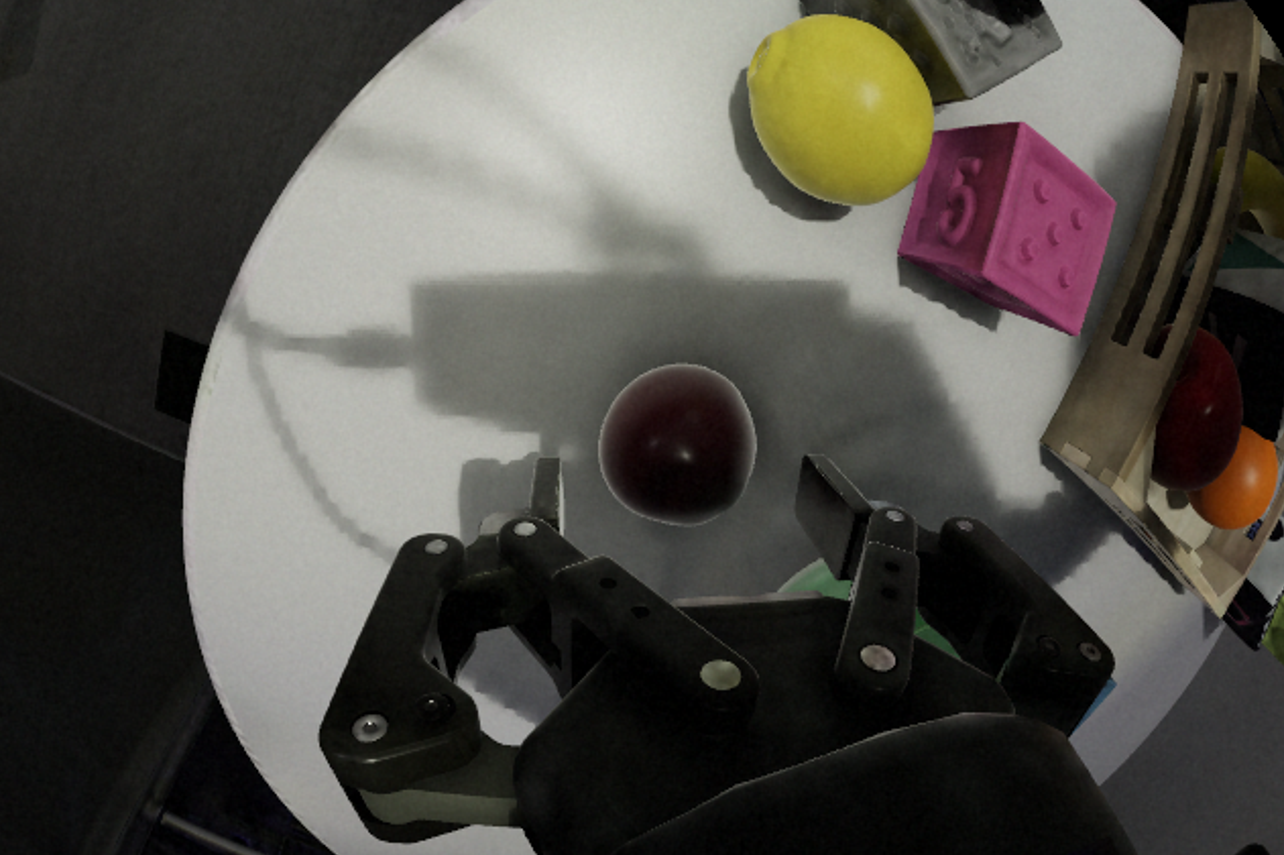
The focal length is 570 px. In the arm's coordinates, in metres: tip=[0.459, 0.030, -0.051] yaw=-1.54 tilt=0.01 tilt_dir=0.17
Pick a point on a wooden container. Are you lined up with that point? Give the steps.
Wooden container: at (1122, 373)
Spot straight below the gripper: (662, 436)
Offset right in the picture ≈ 0.208 m
Offset up in the picture ≈ 0.043 m
Picture right, in the arm's axes = (cos(yaw), sin(yaw)) = (cos(-1.54), sin(-1.54)) = (0.031, -1.000)
Picture up, in the arm's axes = (-sin(yaw), cos(yaw)) = (1.000, 0.031)
Move = offset right · picture right + offset up · picture up = 0.208 · (0.031, -1.000) + 0.043 · (1.000, 0.031) = (0.049, -0.207) m
Target = tip + move = (0.459, 0.030) + (0.049, -0.207) = (0.508, -0.177) m
Length of the move = √(0.049² + (-0.207)²) = 0.213 m
Lined up (within 0.02 m)? 0.213 ≥ 0.02, so no
